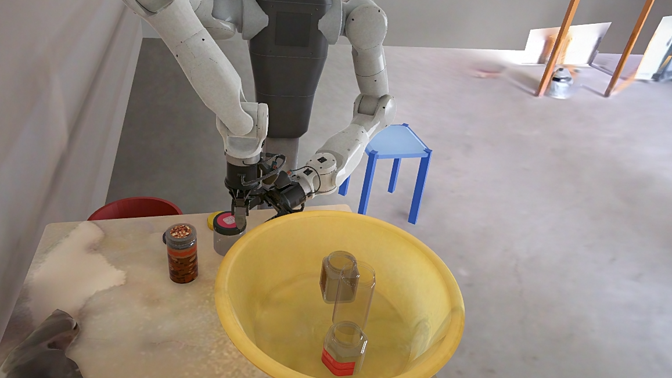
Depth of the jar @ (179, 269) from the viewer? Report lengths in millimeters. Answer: 998
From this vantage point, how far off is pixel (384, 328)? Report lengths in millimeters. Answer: 989
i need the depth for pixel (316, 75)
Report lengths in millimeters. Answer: 1238
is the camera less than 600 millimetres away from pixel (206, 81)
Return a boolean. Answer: False
